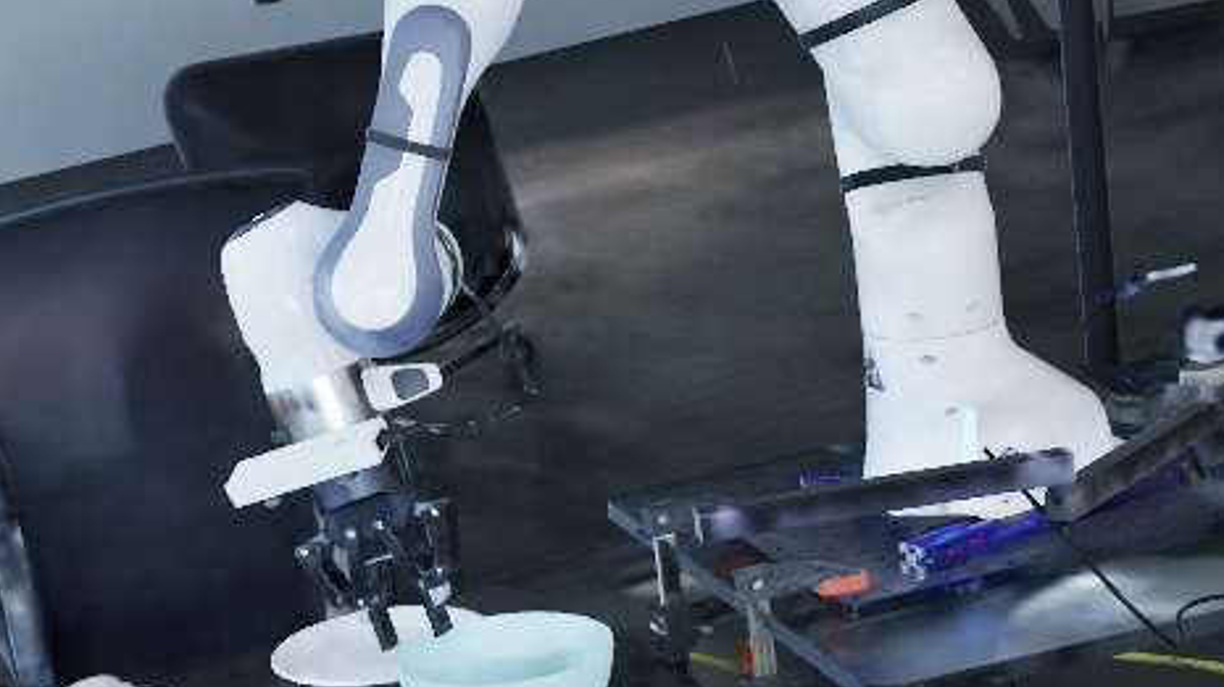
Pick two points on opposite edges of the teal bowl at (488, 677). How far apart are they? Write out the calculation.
True span ~ 15.9 cm
Edges: (400, 680), (607, 680)
Span in pixels = 607 - 400 = 207 px
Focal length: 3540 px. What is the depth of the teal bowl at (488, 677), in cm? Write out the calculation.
Depth = focal length * true span / span in pixels = 3540 * 15.9 / 207 = 271.9 cm
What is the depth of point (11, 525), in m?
3.84
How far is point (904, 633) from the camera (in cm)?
265.0
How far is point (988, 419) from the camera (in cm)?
275.7
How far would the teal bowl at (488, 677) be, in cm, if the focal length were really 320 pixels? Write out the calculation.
Depth = focal length * true span / span in pixels = 320 * 15.9 / 207 = 24.6 cm
